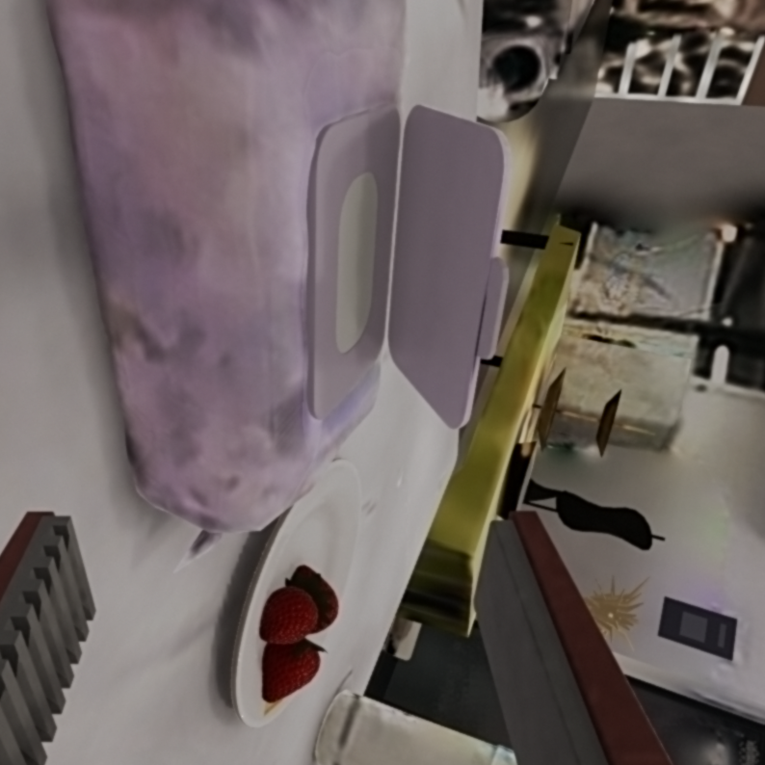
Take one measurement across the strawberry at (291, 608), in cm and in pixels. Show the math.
Actual size ≈ 2.8 cm
Edge pixels: (279, 588), (308, 634)
Size in the image = √((308 − 279)² + (634 − 588)²) = 54 px
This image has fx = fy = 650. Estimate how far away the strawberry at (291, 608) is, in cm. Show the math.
Distance = focal length × actual size / size in the image = 650 × 2.8 / 54 = 33.7 cm
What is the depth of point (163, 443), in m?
0.200
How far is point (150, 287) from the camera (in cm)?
17.0
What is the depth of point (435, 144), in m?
0.184
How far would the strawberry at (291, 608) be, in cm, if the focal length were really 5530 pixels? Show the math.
Distance = focal length × actual size / size in the image = 5530 × 2.8 / 54 = 286.7 cm
